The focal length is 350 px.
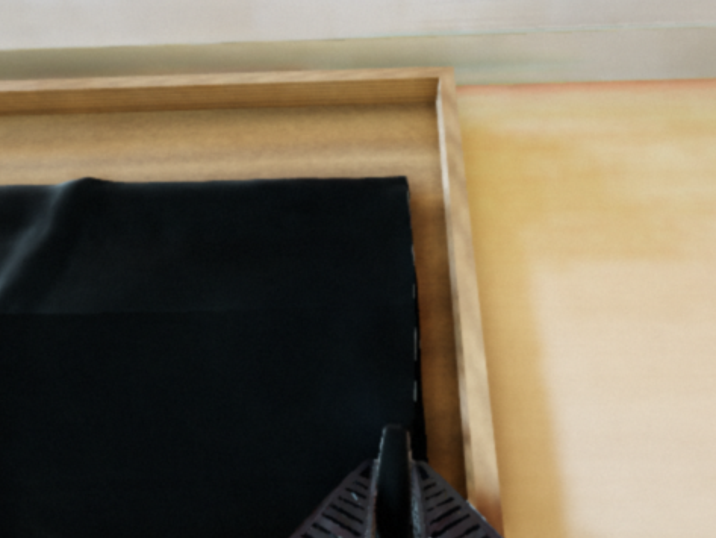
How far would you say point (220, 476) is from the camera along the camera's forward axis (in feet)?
0.418

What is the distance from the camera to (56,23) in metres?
0.217

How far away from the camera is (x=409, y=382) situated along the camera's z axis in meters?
0.121

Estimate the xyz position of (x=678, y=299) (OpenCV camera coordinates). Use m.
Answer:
(0.151, 0.014, 0.150)

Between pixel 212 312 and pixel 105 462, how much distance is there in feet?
0.207

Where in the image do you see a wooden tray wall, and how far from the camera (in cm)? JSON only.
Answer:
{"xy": [149, 97], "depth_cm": 21.0}

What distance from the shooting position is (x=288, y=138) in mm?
201

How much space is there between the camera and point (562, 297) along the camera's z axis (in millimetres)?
157

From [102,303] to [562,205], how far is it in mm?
214

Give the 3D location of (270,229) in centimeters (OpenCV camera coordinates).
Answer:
(-3.8, -1.8, 16.2)

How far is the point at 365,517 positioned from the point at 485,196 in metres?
0.154

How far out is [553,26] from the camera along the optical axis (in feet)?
0.619

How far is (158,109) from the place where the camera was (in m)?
0.218

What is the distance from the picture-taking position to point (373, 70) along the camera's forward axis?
190 mm

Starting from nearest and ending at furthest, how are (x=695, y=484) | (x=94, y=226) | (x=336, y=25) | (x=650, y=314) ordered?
(x=695, y=484) → (x=650, y=314) → (x=94, y=226) → (x=336, y=25)

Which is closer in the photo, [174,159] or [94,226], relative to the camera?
[94,226]

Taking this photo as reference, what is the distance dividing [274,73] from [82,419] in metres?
0.181

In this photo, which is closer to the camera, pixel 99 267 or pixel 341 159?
pixel 99 267
